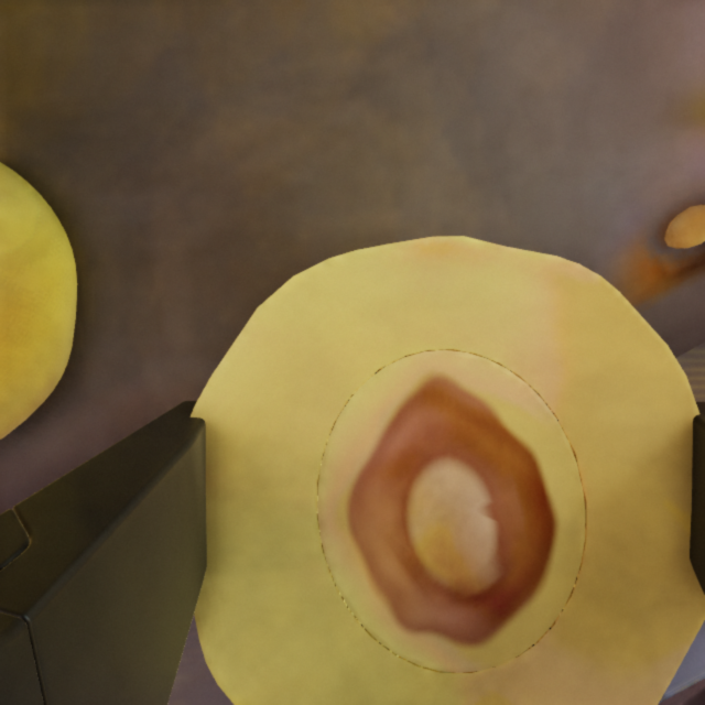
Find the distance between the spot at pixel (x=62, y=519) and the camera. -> That's 7.3 cm.
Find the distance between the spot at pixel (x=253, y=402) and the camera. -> That's 10.0 cm.
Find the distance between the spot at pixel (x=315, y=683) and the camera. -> That's 10.1 cm.
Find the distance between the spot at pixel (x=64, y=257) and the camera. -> That's 14.3 cm.
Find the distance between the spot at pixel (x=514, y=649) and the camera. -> That's 10.2 cm.
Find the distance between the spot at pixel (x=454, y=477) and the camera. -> That's 10.1 cm.
